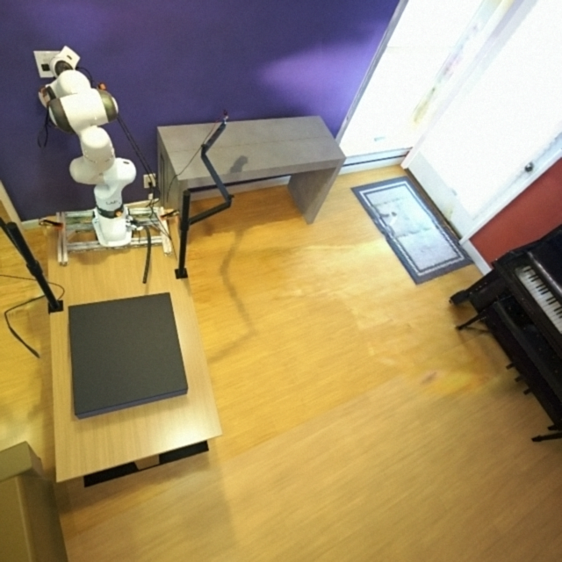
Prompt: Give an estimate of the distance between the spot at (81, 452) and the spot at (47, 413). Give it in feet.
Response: 2.8ft

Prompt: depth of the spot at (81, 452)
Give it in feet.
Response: 4.7ft

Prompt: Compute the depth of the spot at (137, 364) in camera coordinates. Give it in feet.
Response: 5.1ft

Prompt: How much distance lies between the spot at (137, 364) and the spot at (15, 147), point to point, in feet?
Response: 4.8ft

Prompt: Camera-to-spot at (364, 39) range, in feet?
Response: 8.2ft

